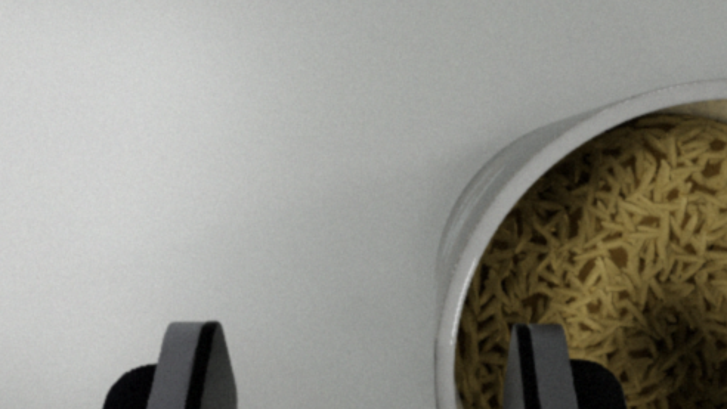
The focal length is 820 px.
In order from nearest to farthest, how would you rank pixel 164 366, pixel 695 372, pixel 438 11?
pixel 164 366 < pixel 695 372 < pixel 438 11

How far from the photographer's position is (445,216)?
21.2cm

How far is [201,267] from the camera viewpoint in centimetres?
21.8

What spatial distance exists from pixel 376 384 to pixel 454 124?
0.234ft

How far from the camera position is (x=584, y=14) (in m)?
0.207

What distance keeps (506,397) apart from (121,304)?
13.2 centimetres

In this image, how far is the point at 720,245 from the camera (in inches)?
6.11

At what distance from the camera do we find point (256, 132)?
21.5 centimetres

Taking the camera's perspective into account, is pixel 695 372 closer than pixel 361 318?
Yes

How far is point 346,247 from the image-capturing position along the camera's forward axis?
0.215 meters

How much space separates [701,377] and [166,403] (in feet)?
0.337

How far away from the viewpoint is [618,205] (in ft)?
0.504

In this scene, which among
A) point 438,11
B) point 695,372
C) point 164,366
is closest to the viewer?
point 164,366

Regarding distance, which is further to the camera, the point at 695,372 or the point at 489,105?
the point at 489,105

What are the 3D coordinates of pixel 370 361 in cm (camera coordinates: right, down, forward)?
(0.2, 4.1, 21.6)

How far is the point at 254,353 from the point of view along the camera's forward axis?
0.717 feet

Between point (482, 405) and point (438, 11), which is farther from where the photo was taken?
point (438, 11)

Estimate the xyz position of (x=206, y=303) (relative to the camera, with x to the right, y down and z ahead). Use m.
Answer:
(-0.041, 0.026, 0.219)

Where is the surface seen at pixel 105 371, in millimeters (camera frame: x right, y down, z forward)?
(-69, 44, 222)

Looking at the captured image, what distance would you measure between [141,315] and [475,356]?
10.5cm

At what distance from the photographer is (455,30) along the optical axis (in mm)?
209

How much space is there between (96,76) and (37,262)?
0.169ft

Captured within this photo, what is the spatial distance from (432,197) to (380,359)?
0.148ft
